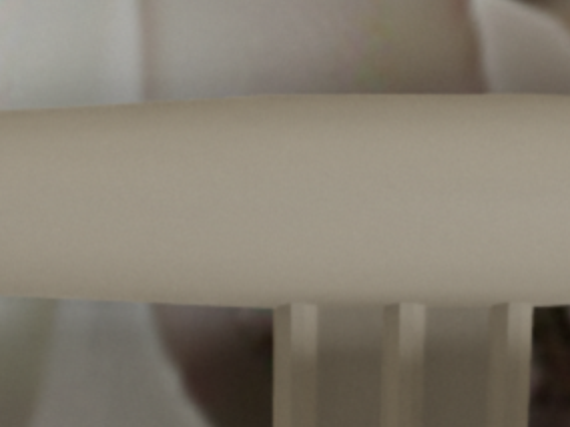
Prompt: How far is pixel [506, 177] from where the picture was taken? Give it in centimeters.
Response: Approximately 10.3cm.

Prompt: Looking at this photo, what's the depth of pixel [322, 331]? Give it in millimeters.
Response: Approximately 110mm.

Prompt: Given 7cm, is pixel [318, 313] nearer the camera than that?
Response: No.

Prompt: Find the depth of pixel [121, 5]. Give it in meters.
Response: Approximately 0.112m.

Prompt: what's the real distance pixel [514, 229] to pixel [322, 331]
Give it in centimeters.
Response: Approximately 1.4cm.

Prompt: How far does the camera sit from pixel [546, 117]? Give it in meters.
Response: Approximately 0.105m.

